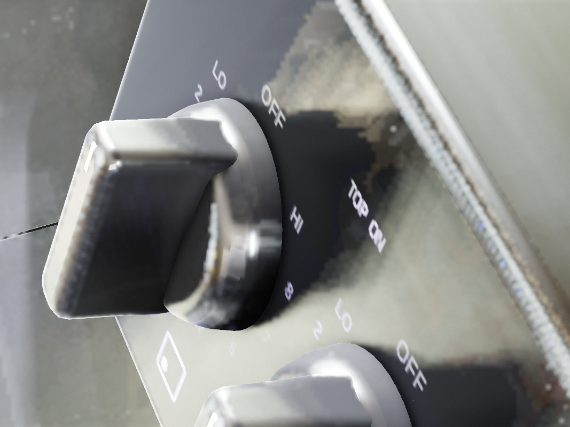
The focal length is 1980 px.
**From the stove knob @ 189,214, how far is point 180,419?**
about 0.068 m

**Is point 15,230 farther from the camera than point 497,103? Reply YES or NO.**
YES

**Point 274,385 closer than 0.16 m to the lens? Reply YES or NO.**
NO

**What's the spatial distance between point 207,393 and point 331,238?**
about 0.072 m

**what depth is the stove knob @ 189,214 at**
about 0.420 m

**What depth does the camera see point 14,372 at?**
about 0.627 m

